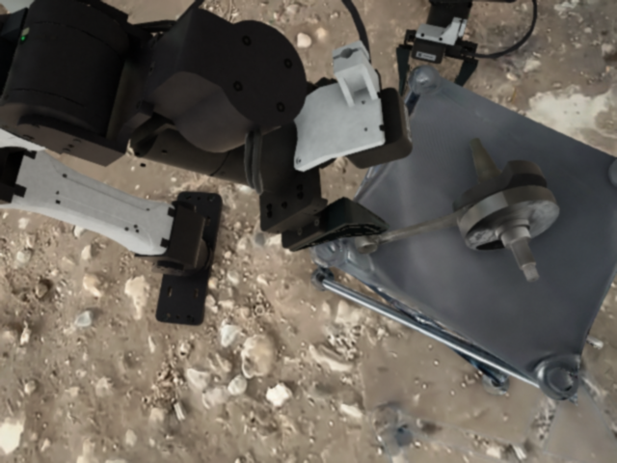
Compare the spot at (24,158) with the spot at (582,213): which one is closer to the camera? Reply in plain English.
Looks like the spot at (24,158).
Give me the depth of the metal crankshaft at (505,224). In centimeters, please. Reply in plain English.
It's about 55.6 centimetres away.
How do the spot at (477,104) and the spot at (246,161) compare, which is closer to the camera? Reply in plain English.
The spot at (246,161), I think.
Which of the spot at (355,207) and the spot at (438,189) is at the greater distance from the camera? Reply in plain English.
The spot at (438,189), I'd say.
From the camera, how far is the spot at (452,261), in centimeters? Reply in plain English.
61.8 centimetres from the camera.
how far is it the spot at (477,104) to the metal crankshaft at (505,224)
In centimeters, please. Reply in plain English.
Roughly 16.6 centimetres.
